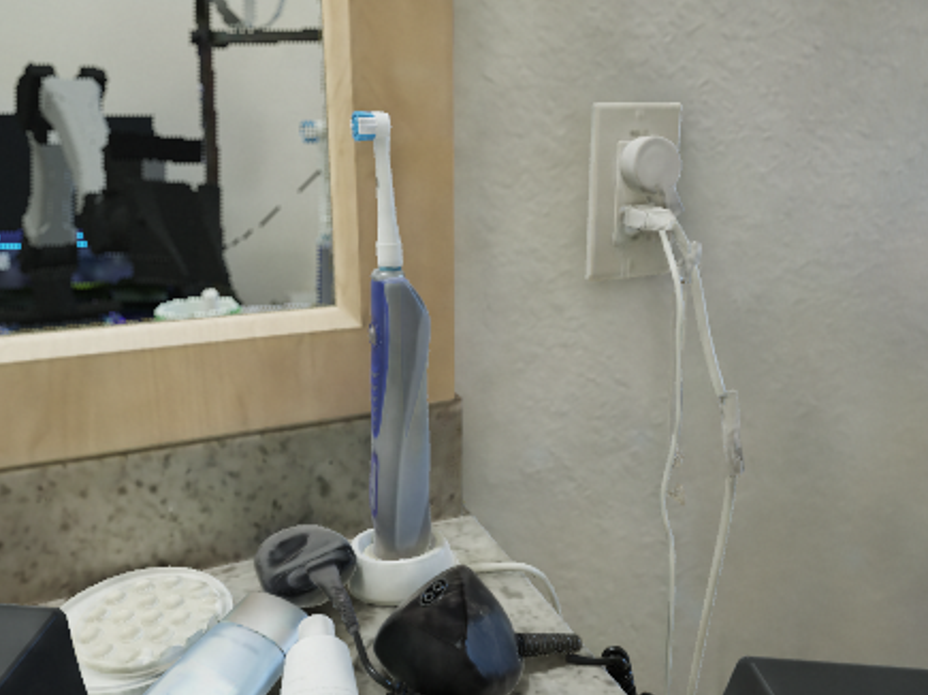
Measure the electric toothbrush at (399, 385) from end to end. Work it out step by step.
Actual span ≈ 15.5 cm
Endpoints: (399, 271), (399, 560)
Apparent span = 560 - 271 = 289 px
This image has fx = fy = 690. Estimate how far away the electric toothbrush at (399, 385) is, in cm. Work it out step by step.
Depth = focal length * actual span / apparent span = 690 * 15.5 / 289 = 37.0 cm
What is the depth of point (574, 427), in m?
0.49
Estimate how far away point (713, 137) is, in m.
0.48
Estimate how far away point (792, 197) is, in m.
0.52
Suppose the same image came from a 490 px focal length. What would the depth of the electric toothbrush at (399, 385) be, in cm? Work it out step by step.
Depth = focal length * actual span / apparent span = 490 * 15.5 / 289 = 26.3 cm
